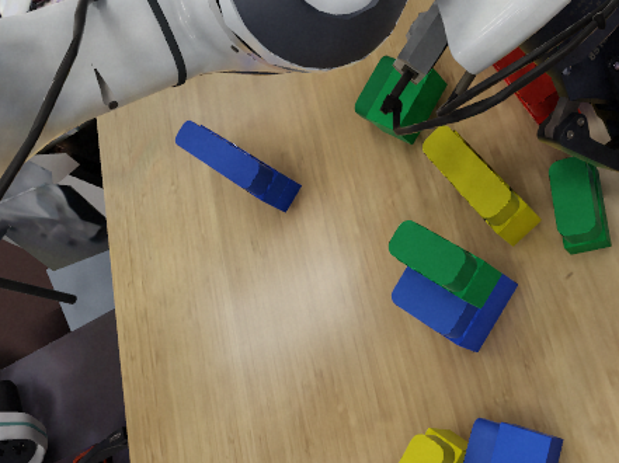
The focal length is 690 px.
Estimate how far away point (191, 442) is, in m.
0.659
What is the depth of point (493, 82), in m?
0.349
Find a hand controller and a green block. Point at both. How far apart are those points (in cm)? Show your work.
Hand controller: at (7, 456), depth ≈ 81.1 cm
Green block: at (428, 256), depth ≈ 47.7 cm
Offset across the image ≈ 53.1 cm
Depth offset = 81.1 - 47.7 = 33.4 cm
Straight-line distance = √(offset across the image² + depth offset²) = √(53.1² + 33.4²) = 62.7 cm
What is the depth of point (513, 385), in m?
0.527
